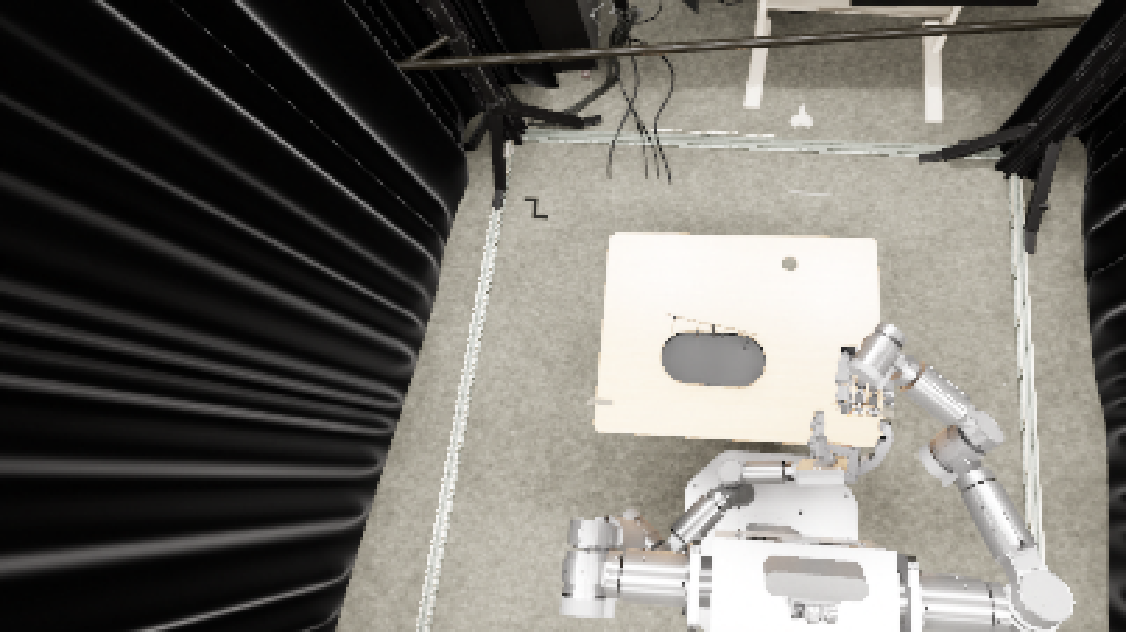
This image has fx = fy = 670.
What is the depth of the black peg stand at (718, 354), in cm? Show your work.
Actual span ≈ 29.4 cm
Endpoints: (662, 351), (764, 358)
Span in pixels = sqrt((764 - 662)^2 + (358 - 351)^2) = 102 px
Depth = focal length * actual span / span in pixels = 670 * 29.4 / 102 = 193.1 cm
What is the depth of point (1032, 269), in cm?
255.2
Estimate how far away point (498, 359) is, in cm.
267.5
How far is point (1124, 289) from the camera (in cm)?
220.4
